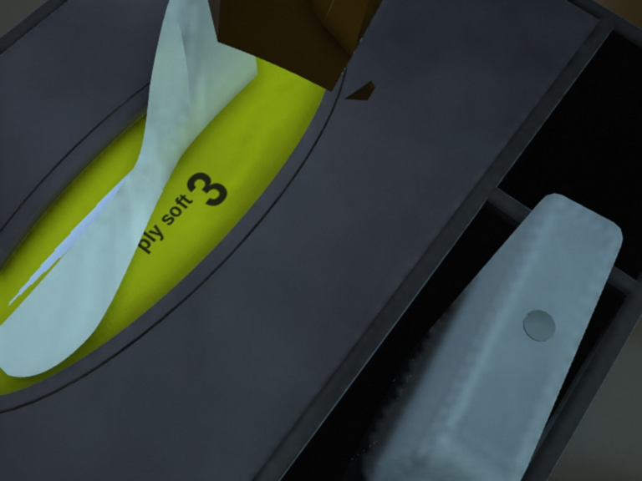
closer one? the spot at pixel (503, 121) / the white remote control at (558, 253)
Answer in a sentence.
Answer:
Between the spot at pixel (503, 121) and the white remote control at (558, 253), the one that comes first in depth is the white remote control at (558, 253).
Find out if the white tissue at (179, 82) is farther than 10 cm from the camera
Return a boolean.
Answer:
true
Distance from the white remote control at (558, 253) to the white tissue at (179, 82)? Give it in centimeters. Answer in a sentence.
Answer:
Measured point to point, the white tissue at (179, 82) and the white remote control at (558, 253) are 8.0 cm apart.
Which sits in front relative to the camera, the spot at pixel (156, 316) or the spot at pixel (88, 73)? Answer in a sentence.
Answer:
Between the spot at pixel (88, 73) and the spot at pixel (156, 316), the nearer to the camera turns out to be the spot at pixel (156, 316).
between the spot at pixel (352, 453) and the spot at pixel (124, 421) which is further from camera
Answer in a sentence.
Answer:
When the spot at pixel (352, 453) and the spot at pixel (124, 421) are compared by camera distance, the farther is the spot at pixel (352, 453).
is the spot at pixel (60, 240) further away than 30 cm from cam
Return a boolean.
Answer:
false
